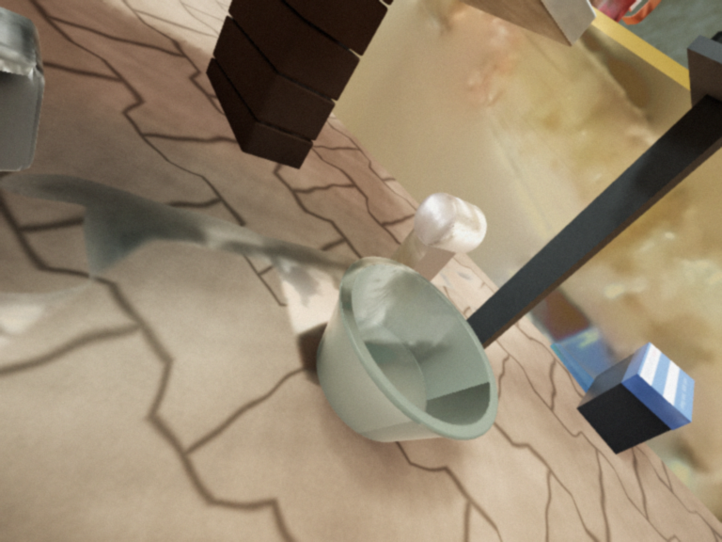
<question>Distance from camera to the spot at pixel (601,392): does it exceed 1000 mm? (yes/no)</question>
<answer>no</answer>
<question>Distance from camera to the flat blue box at (582,374): does it exceed 410 mm? (yes/no)</question>
<answer>yes</answer>
<question>Distance from camera to the pearly white cylinder at (459,225): does it exceed 200 mm? (yes/no)</question>
<answer>yes</answer>
<question>Distance from camera to the blue striped cardboard box at (655,369): does it exceed 400 mm? (yes/no)</question>
<answer>yes</answer>
